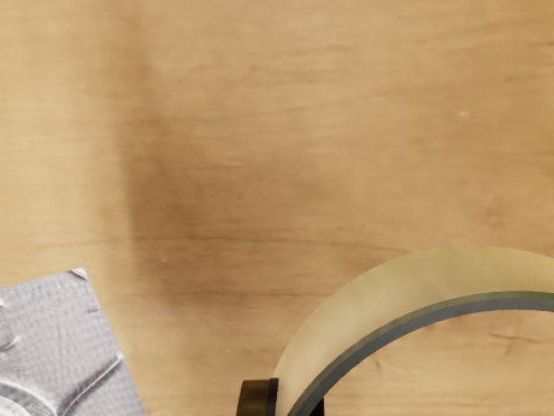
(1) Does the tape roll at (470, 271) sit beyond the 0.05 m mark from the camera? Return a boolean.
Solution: true
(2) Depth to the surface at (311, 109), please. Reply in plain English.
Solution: The z-distance from the camera to the surface at (311, 109) is 0.201 m.
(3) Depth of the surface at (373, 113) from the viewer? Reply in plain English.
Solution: The depth of the surface at (373, 113) is 0.200 m.
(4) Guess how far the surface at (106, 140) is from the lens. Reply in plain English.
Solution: Looking through the camera, the surface at (106, 140) is about 0.207 m away.
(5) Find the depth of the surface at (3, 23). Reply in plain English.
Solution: The depth of the surface at (3, 23) is 0.197 m.
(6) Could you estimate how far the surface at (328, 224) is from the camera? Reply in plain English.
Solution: The distance between the lens and the surface at (328, 224) is 0.212 m.
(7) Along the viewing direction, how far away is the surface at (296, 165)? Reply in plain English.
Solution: The distance between the lens and the surface at (296, 165) is 0.206 m.
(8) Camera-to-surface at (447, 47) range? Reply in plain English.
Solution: Seen from the camera, the surface at (447, 47) lies at a depth of 0.193 m.
